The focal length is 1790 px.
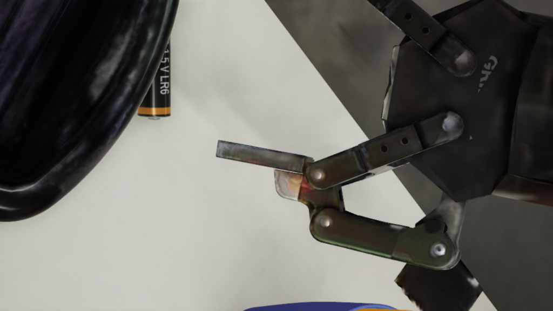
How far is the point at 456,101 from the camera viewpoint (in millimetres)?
709

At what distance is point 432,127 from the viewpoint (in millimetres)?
703

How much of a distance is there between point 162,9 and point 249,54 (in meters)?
0.079

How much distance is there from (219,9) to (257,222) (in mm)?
98

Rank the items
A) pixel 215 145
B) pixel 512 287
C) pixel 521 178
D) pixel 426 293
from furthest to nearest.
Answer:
pixel 512 287
pixel 426 293
pixel 215 145
pixel 521 178

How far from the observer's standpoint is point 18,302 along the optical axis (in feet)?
2.390

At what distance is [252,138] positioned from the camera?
794mm

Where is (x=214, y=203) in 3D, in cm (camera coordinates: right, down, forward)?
(-2.7, 2.1, 78.4)

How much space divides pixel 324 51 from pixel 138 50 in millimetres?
1094

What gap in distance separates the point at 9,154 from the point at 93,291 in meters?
0.073

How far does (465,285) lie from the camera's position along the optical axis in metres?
0.884

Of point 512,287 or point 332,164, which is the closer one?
point 332,164

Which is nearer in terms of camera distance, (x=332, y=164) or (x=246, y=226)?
(x=332, y=164)

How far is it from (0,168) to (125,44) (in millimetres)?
70

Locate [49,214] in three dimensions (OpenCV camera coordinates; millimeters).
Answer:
(-93, 24, 733)

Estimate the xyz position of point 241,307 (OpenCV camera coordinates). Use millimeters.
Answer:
(-16, 68, 799)

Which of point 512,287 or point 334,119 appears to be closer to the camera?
point 334,119

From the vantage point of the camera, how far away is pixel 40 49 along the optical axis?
0.719m

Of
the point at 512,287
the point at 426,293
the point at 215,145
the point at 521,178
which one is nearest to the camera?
the point at 521,178

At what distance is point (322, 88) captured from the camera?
81.5cm

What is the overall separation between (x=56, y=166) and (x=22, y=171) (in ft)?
0.047

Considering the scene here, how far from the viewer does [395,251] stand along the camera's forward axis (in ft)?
2.326

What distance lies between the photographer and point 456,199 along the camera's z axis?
2.333 feet
